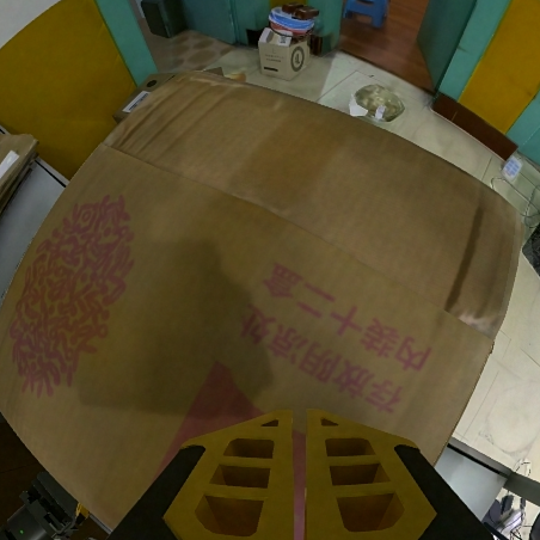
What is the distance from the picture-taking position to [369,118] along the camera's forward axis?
1116 mm

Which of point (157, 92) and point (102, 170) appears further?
point (157, 92)

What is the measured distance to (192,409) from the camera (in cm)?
13.0

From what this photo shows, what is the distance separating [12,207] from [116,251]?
569mm

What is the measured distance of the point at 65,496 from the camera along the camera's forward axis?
19.3cm

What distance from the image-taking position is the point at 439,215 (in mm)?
148

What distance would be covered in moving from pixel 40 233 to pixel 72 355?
95mm

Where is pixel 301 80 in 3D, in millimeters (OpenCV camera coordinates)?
(160, -1164, 1552)

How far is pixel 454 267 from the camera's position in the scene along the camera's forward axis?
0.449ft

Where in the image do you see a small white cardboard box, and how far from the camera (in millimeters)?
(280, 55), 1404 millimeters

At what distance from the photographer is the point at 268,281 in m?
0.14

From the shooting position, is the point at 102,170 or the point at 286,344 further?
the point at 102,170

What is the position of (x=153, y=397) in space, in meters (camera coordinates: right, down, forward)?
(-0.061, 0.063, 0.133)

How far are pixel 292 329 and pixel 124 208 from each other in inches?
4.84

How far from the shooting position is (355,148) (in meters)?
0.17

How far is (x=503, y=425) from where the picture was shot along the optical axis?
34.42 inches

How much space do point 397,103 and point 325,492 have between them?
4.859ft

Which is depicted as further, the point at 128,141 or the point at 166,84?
the point at 166,84
